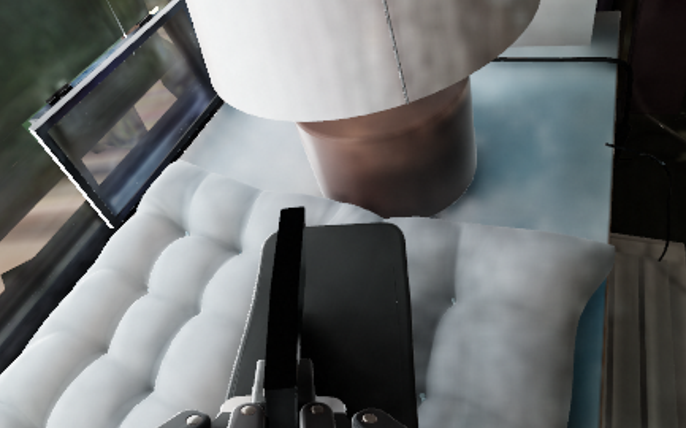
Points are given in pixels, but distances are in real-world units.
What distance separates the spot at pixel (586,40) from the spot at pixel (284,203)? 39 centimetres.
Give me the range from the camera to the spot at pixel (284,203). 39 centimetres.
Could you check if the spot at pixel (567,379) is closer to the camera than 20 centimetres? No.
